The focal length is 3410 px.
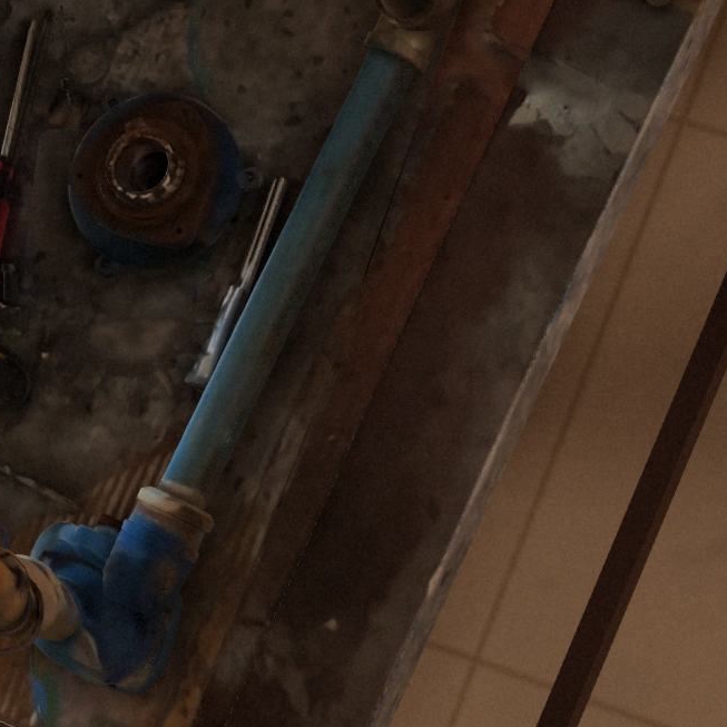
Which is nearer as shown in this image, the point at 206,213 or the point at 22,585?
the point at 22,585

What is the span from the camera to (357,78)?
1.86m

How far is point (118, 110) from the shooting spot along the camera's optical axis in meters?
1.91

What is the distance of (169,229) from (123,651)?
235 mm

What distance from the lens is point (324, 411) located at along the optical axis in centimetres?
186.2

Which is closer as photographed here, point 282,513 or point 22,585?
point 22,585

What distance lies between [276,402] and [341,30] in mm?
216

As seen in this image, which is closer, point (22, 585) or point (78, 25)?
point (22, 585)

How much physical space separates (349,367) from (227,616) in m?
0.15

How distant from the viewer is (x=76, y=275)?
1.92m

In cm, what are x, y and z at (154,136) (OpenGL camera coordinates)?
(-11.5, 12.5, -187.7)

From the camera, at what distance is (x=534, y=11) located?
1.89 metres

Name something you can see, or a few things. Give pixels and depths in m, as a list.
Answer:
- rusty blue housing (149, 216): 1.875 m

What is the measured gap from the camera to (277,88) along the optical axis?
191.3cm

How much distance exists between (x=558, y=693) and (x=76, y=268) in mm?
582

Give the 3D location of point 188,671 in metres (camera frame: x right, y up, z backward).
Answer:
(-0.095, -0.167, -1.842)

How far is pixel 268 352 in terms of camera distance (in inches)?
72.45

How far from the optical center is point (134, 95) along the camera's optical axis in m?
1.93
